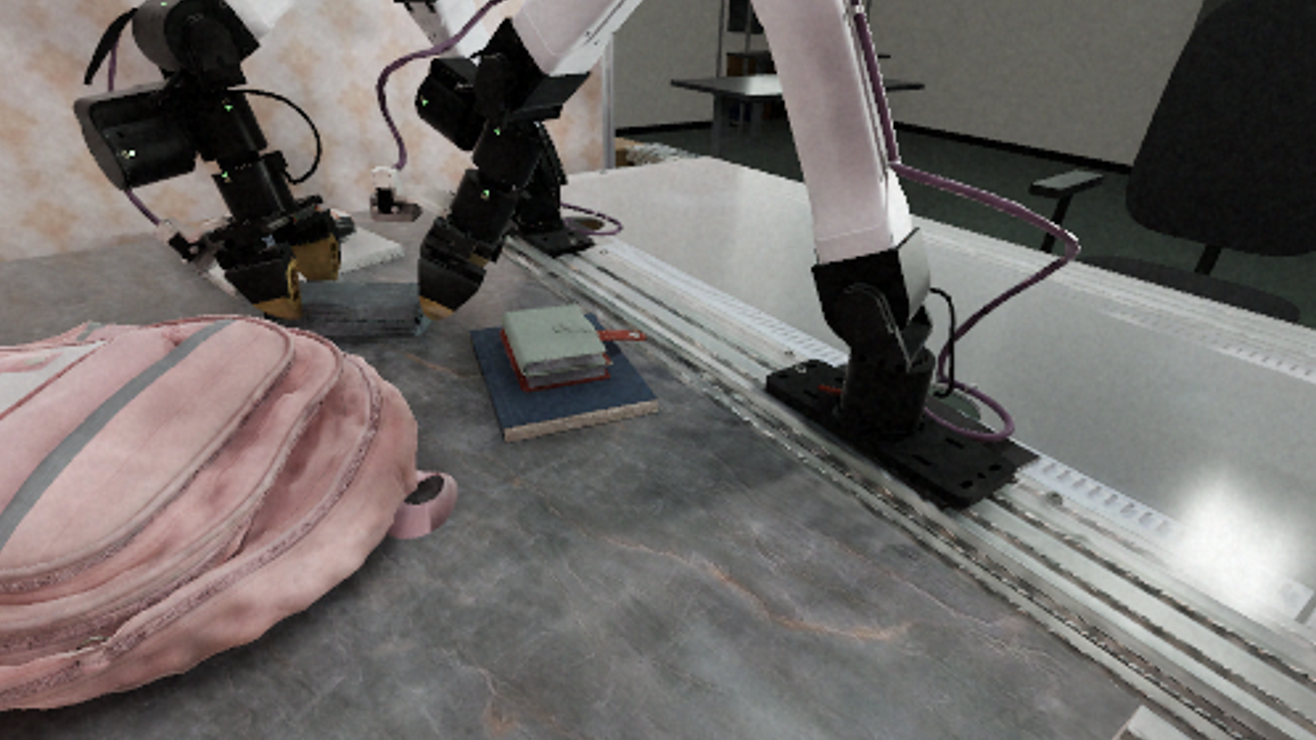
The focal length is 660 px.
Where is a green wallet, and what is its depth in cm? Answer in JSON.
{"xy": [532, 344], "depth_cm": 55.9}
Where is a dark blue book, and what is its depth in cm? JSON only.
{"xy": [513, 426], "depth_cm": 50.7}
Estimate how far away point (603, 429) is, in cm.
53.0
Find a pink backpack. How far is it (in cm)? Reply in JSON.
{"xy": [104, 529], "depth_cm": 32.0}
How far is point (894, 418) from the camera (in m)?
0.495
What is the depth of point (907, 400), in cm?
48.7
